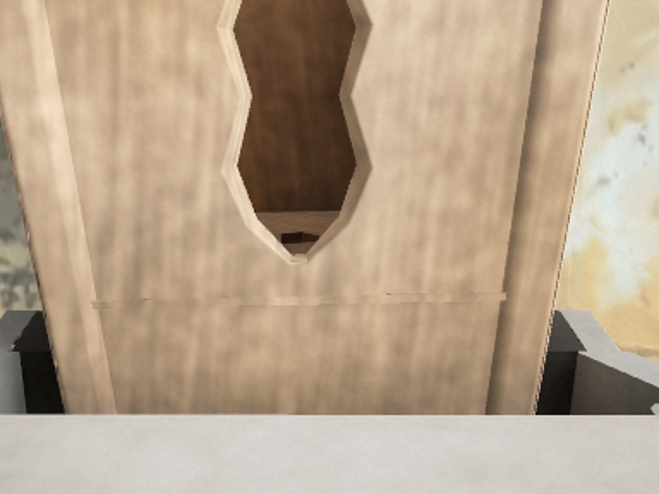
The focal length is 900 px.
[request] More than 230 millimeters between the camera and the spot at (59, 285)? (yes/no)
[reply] no
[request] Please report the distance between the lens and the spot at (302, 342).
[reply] 123 millimeters
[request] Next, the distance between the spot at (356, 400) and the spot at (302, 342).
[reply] 12 millimeters
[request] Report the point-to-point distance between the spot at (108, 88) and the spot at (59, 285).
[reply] 27 millimeters
